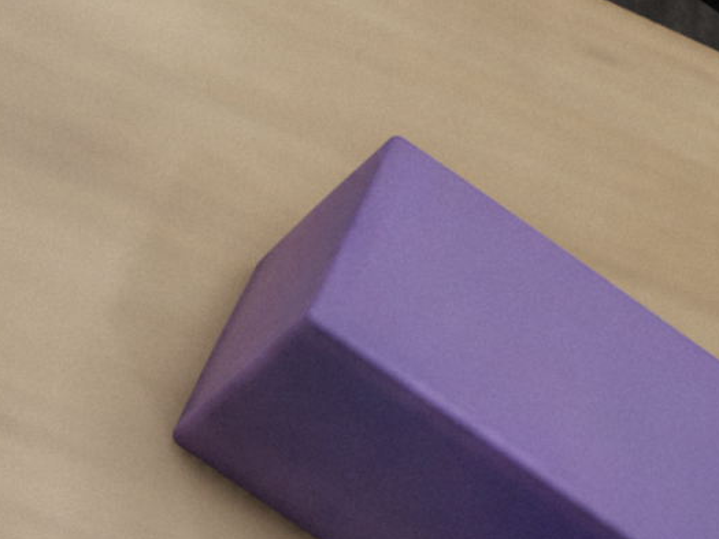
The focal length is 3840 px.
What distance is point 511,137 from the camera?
1.943 feet

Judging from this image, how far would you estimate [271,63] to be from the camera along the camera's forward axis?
1.886 feet

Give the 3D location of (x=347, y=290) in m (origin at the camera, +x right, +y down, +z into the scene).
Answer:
(-0.002, 0.003, 0.507)

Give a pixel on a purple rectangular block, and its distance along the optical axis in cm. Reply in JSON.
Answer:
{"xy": [485, 448], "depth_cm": 50.8}

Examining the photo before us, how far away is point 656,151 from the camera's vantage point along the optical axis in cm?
60.7

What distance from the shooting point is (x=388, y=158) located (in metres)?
0.52

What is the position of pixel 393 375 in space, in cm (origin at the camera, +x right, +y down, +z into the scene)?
(0.4, 1.4, 50.4)

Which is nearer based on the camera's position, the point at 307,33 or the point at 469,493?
the point at 469,493

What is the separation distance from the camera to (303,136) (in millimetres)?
571

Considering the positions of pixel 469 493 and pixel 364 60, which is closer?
pixel 469 493

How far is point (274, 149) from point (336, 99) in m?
0.02

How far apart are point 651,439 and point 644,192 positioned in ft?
0.29

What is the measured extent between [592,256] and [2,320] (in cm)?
10.6

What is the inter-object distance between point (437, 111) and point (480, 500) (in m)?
0.09

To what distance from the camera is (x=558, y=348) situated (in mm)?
520

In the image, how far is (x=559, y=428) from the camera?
513mm

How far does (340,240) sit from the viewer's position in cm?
51.3
